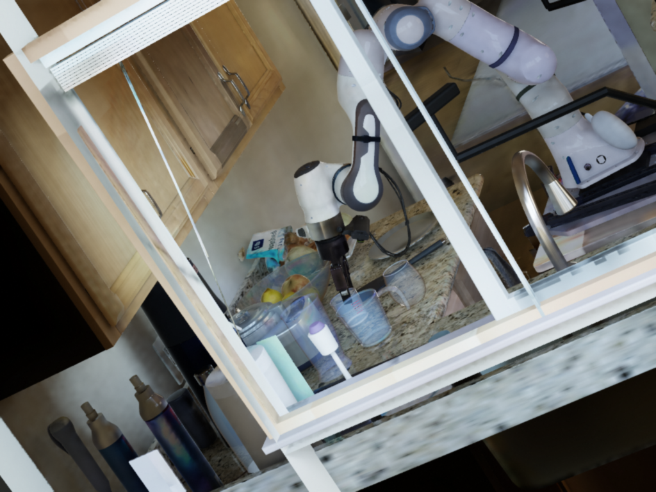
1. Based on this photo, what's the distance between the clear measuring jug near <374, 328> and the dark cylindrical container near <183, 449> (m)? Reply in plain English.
Best guess: 0.64 m.
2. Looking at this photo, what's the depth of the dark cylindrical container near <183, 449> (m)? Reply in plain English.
3.33 m, roughly.
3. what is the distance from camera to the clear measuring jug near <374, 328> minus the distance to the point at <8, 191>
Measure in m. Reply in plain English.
by 0.70 m
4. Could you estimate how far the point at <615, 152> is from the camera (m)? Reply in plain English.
I'd estimate 3.95 m.
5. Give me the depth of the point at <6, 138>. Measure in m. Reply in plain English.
About 3.08 m from the camera.
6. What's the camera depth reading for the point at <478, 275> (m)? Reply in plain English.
Estimated at 2.86 m.
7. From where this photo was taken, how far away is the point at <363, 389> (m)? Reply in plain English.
2.98 m, roughly.
